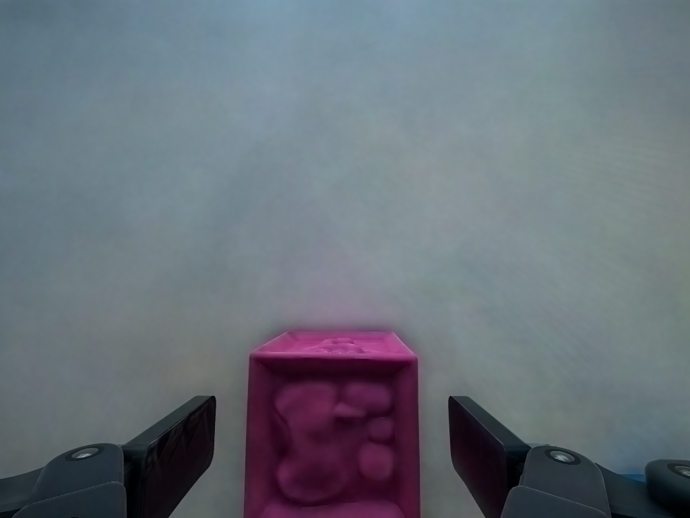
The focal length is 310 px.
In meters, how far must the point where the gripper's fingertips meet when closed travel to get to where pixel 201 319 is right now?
0.083

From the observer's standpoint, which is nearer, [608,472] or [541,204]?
[608,472]

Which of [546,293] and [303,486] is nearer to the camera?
[303,486]

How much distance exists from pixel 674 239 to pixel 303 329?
0.637ft

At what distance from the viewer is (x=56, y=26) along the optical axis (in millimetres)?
171

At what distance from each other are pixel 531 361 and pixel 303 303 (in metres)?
0.116

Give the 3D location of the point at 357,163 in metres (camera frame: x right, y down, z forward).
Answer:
(0.007, -0.050, 0.162)

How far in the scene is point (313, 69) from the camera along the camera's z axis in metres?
0.168

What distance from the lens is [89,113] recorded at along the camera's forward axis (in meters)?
0.165

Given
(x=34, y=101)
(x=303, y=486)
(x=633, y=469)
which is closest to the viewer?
(x=303, y=486)

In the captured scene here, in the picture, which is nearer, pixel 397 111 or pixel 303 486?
pixel 303 486

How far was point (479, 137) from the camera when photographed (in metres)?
0.163

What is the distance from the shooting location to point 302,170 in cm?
16.1

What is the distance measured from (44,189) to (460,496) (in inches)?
10.18

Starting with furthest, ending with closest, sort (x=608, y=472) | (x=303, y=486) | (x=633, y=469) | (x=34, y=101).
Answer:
1. (x=34, y=101)
2. (x=633, y=469)
3. (x=303, y=486)
4. (x=608, y=472)

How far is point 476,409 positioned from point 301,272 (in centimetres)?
9.7

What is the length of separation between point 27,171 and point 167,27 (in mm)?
108

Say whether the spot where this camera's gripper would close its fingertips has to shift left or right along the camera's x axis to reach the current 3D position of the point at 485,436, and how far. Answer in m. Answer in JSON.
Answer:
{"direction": "right", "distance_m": 0.039}

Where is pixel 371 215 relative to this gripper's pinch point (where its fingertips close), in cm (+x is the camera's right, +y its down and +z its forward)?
(1.8, -8.0, 4.6)

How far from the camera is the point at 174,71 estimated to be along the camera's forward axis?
0.168 m

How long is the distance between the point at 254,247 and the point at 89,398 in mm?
107

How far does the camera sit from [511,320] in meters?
0.153

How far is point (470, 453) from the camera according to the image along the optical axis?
0.085 meters

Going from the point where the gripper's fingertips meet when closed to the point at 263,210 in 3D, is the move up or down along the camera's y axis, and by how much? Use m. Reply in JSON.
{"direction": "up", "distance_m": 0.083}

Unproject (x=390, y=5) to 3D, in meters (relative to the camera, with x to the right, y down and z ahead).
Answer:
(0.025, -0.141, 0.172)

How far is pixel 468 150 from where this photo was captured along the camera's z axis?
6.39 inches

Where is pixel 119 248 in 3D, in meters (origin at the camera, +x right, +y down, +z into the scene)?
(-0.115, -0.005, 0.157)
